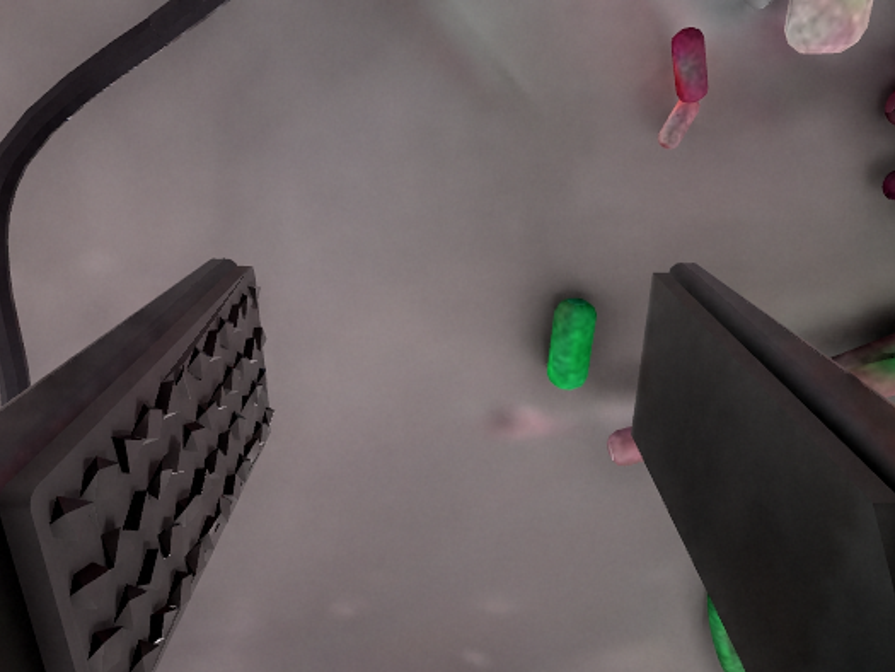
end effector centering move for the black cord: Left 5.2 cm, up 2.9 cm
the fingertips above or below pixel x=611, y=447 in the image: Above
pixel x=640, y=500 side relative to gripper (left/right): Right
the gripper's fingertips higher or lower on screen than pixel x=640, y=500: Higher
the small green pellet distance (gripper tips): 6.1 cm
